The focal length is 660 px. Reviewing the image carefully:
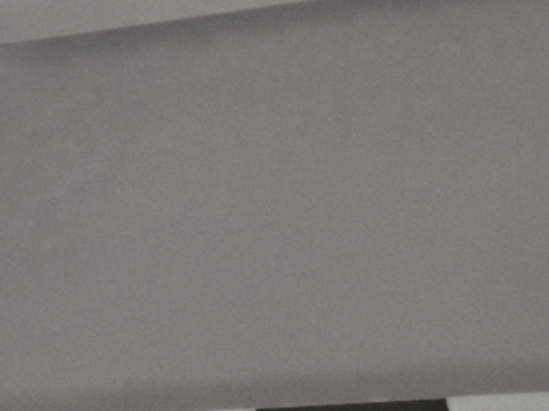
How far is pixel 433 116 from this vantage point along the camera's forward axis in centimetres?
15.9

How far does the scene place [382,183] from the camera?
163 mm

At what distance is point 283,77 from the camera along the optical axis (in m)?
0.164

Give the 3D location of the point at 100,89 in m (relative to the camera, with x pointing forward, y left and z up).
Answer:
(0.172, 0.045, 0.030)

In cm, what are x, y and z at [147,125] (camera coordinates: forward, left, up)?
(17.1, 3.3, 2.1)

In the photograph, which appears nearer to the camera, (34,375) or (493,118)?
(493,118)

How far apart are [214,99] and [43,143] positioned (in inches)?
1.91

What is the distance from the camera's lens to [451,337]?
0.165 m

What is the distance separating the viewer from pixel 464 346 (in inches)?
6.50

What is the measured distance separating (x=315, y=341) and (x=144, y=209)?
0.056m

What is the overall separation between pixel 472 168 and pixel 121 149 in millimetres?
89

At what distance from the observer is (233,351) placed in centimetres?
17.4

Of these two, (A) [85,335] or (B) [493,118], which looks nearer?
(B) [493,118]

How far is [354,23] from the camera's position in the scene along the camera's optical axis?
160 millimetres

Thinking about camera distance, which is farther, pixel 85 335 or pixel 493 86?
pixel 85 335

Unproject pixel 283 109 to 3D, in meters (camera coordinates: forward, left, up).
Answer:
(0.165, -0.002, 0.024)

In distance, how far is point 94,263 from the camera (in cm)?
17.7

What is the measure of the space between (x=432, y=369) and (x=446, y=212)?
4.0cm

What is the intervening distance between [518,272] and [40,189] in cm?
12.6

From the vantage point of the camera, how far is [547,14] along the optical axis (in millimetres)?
153
